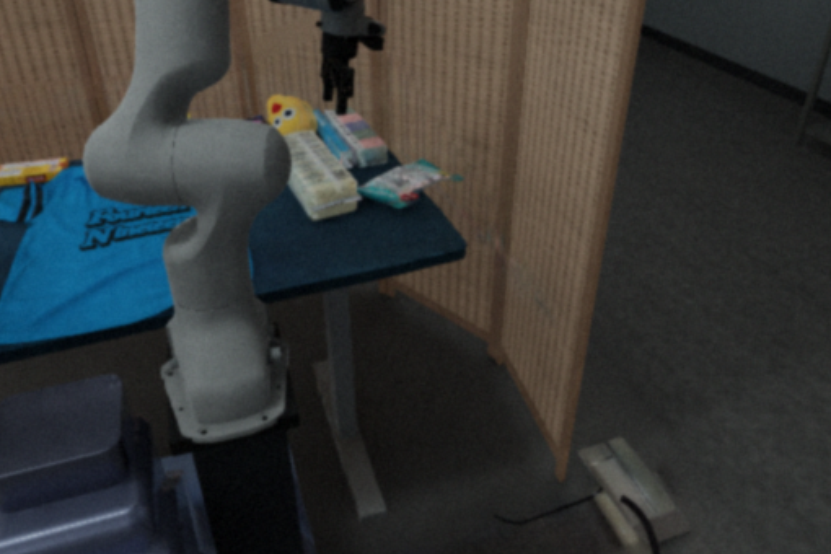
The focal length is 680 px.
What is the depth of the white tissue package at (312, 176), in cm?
146.9
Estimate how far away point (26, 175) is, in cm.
155.4
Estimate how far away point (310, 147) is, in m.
1.548
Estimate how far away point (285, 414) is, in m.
0.925
